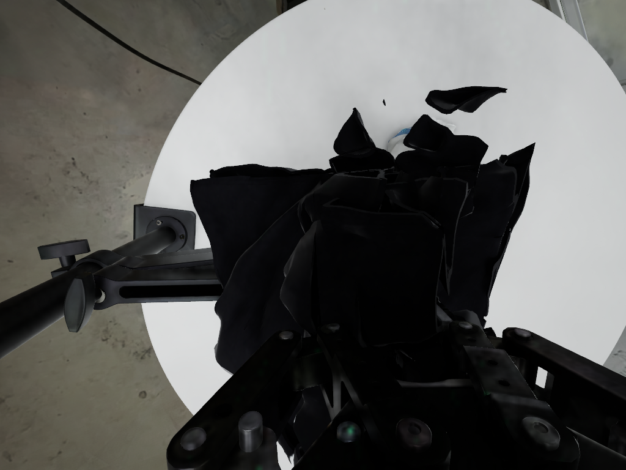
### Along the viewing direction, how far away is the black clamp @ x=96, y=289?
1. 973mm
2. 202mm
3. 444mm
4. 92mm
2.

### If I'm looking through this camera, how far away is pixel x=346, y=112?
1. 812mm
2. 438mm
2.

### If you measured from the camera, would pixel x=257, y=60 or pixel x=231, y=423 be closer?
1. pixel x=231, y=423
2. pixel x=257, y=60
1.

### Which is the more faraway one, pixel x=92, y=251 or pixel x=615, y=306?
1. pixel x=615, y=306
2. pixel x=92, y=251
2.

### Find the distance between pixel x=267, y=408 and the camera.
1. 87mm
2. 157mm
1.

